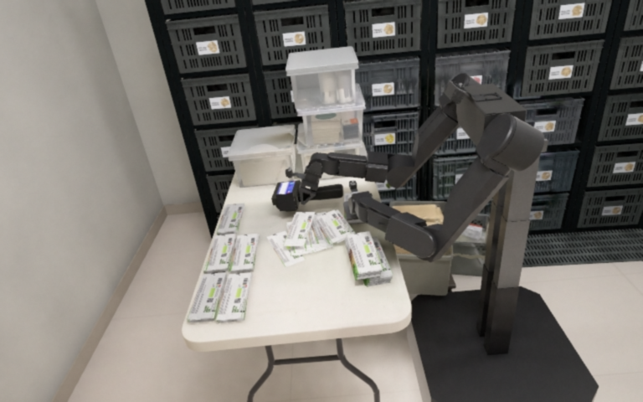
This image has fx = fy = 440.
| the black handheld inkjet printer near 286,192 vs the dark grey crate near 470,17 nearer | The black handheld inkjet printer. |
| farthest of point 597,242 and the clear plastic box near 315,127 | Point 597,242. |
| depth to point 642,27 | 211 centimetres. |
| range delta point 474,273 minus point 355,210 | 95 centimetres. |
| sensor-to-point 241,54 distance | 224 centimetres. |
